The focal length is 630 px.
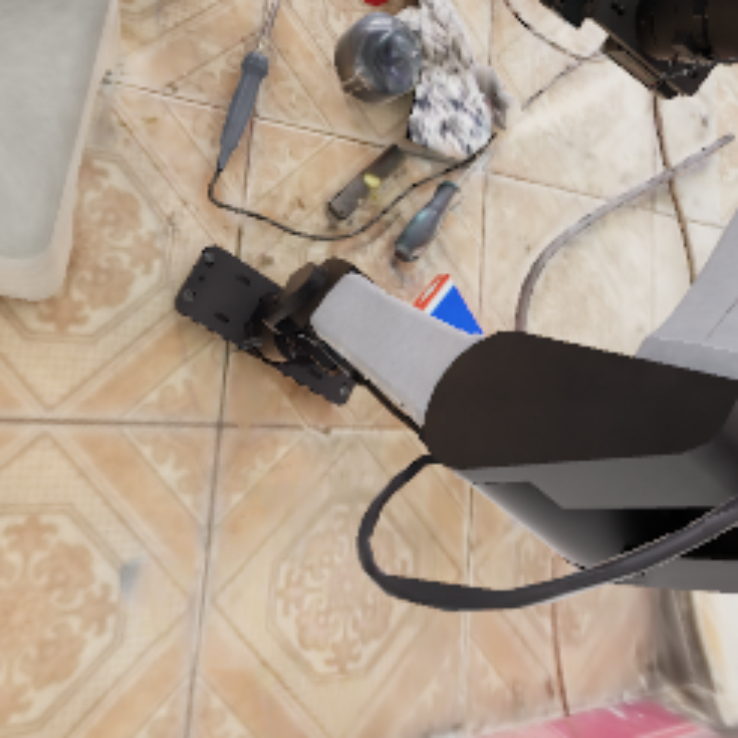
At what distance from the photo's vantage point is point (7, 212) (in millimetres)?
361

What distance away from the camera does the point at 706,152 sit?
0.941 meters

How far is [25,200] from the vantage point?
1.199 ft

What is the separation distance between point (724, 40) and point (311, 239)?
1.301ft

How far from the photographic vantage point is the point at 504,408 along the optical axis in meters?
0.256

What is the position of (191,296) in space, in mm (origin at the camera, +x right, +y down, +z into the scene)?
(-162, -70, 554)

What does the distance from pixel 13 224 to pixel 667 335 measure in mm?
358

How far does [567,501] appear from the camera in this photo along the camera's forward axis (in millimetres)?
247

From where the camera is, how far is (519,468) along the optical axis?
0.238m

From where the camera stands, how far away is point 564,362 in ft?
0.805

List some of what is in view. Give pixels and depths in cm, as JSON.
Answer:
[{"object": "dark grey end cap", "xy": [393, 55], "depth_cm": 60.1}, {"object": "mottled rag", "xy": [447, 115], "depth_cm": 68.3}]

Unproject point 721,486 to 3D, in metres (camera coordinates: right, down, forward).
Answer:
(0.097, 0.028, 0.204)

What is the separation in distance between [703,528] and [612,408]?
0.046 meters

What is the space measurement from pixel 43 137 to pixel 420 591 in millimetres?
342

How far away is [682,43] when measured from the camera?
0.353 m
